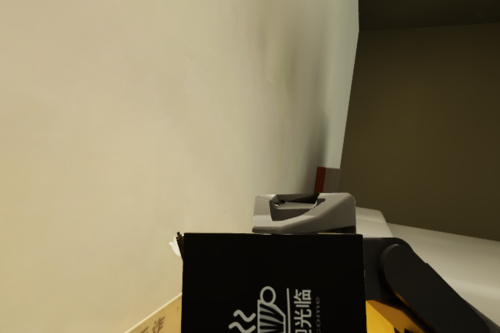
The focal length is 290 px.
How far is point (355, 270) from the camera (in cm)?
12.4
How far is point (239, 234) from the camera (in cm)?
12.8
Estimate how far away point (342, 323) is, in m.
0.122
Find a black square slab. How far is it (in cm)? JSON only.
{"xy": [290, 331], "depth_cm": 12.2}
